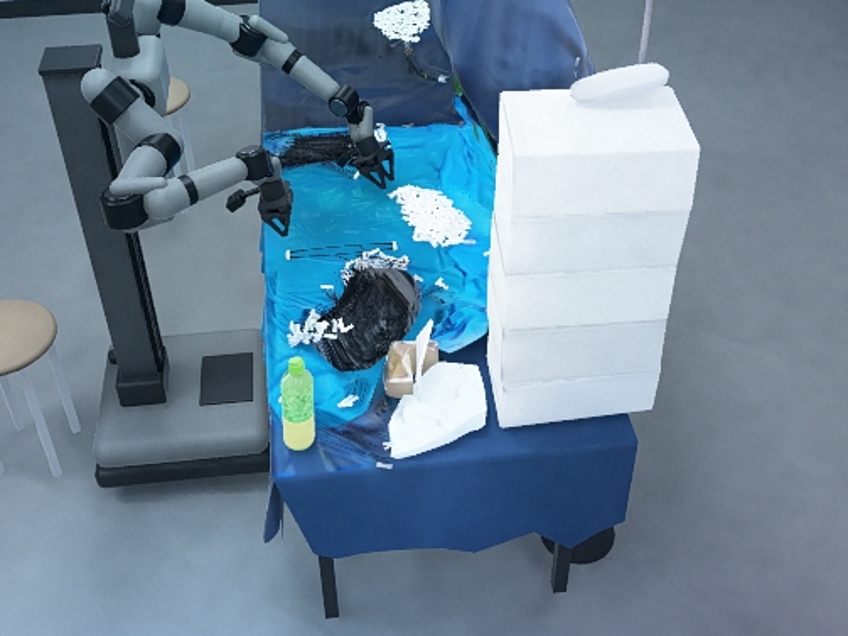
Question: In the real world, how wide is the white box seen at (x=594, y=159)?
Answer: My estimate is 0.34 meters.

Question: Find the real distance, not the image one, between the white box seen at (x=594, y=159) and the stacked white boxes seen at (x=629, y=388).
Answer: roughly 0.56 meters

Question: Of the white sheet seen at (x=415, y=417) and the white box seen at (x=594, y=159), which has the smaller depth?
Answer: It's the white box.

